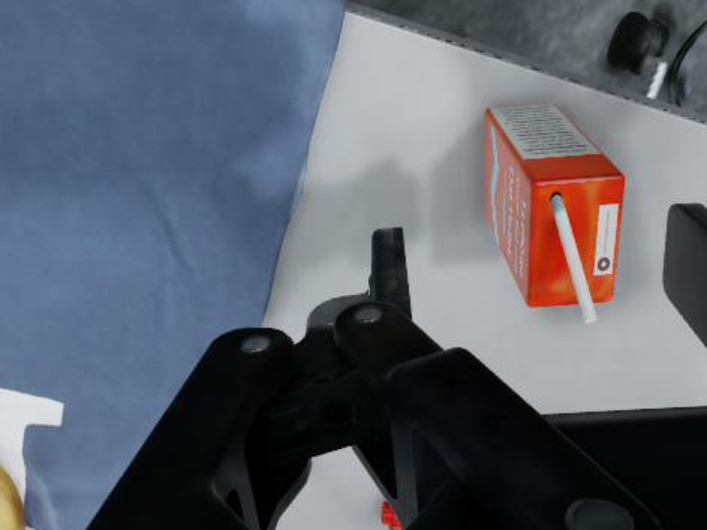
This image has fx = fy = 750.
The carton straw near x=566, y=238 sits 24.4 centimeters from the camera.
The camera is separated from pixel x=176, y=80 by 31.2 centimeters.
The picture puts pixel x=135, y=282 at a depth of 35.6 centimeters.
